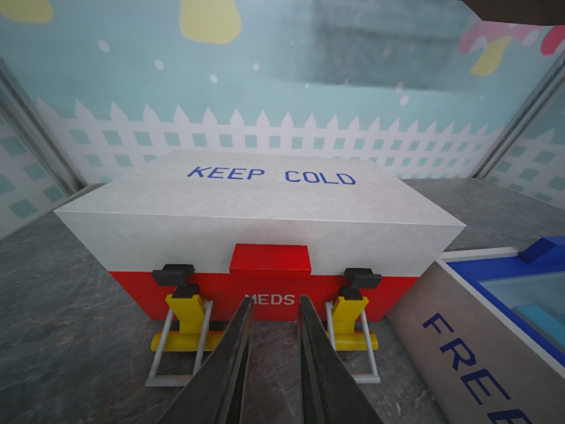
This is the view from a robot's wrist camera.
Question: Report the depth value at the cooler at pixel [214, 238]. Use cm.
Answer: The cooler at pixel [214, 238] sits about 9.7 cm away.

Question: Can you estimate how far the spot at [244, 107] is from the spot at [549, 266] in cm?
Answer: Around 47.5 cm.

Question: How far into the scene is the spot at [123, 140], counting from the camera in cm?
Answer: Around 36.8 cm.

Question: How far does the spot at [432, 137] lie from the point of view of this shot in cm?
Answer: I'd estimate 48.5 cm.

Question: How far from the cooler at pixel [214, 238] is the spot at [470, 423] in cm?
Answer: About 20.1 cm, straight-line.

